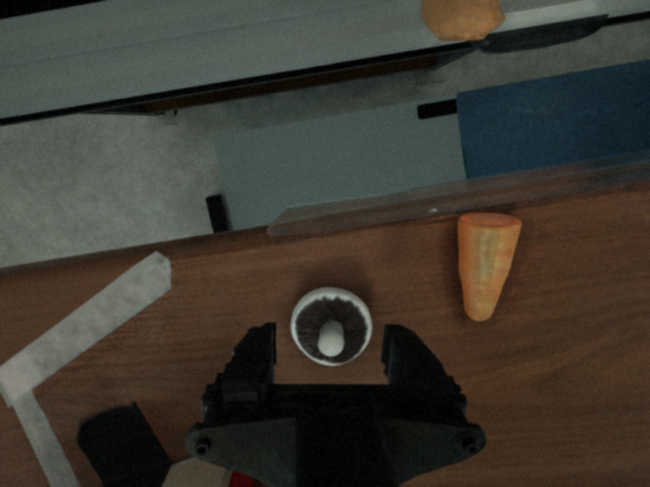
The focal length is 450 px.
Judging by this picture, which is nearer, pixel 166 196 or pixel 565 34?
pixel 565 34

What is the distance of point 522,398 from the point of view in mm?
277

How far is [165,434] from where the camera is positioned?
28.6 cm

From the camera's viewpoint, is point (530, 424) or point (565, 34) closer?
point (565, 34)

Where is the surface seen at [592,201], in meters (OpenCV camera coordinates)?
(0.145, -0.023, 0.244)

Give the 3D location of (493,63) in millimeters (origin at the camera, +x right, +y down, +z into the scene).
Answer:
(313, -335, 835)

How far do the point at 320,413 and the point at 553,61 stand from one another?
2.945 ft

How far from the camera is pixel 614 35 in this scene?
0.820m

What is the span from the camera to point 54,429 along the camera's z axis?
286mm

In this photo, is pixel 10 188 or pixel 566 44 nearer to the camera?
pixel 566 44

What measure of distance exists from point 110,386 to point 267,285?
0.395 feet

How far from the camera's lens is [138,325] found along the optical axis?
0.874 feet

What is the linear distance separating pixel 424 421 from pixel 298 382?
138 mm

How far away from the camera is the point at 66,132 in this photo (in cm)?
87.6

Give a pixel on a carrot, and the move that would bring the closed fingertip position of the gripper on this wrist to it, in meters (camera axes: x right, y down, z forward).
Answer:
(497,231), offset (0.081, -0.053, 0.005)

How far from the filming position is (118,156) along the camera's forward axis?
88.8 cm

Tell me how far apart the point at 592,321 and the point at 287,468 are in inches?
8.04

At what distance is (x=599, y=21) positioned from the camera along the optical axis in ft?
0.655
